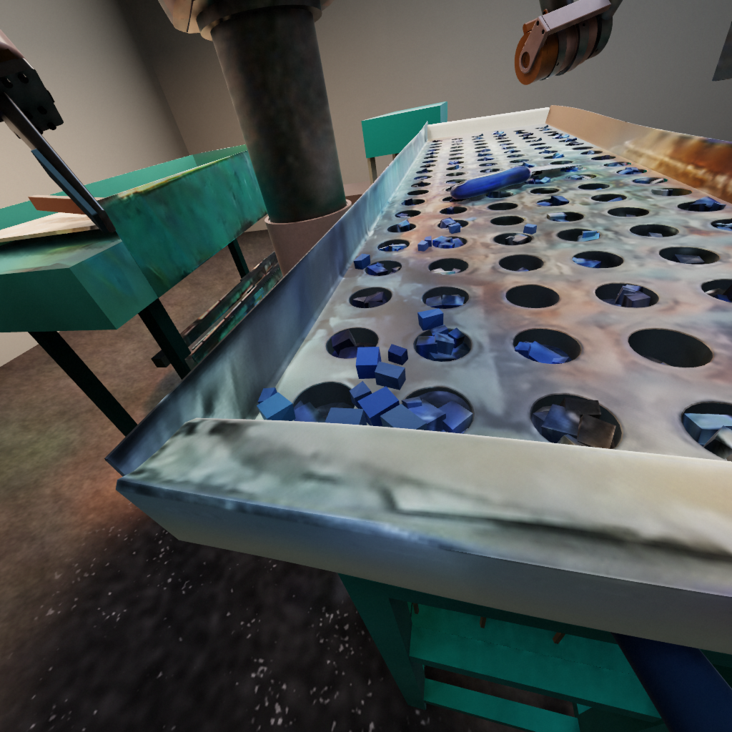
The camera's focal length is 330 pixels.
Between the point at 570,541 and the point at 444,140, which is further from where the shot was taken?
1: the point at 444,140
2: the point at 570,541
1
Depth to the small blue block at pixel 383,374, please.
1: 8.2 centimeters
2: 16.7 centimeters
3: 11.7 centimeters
2
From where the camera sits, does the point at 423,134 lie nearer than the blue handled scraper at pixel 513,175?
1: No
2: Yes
1
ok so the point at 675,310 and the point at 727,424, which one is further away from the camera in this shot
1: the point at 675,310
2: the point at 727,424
1
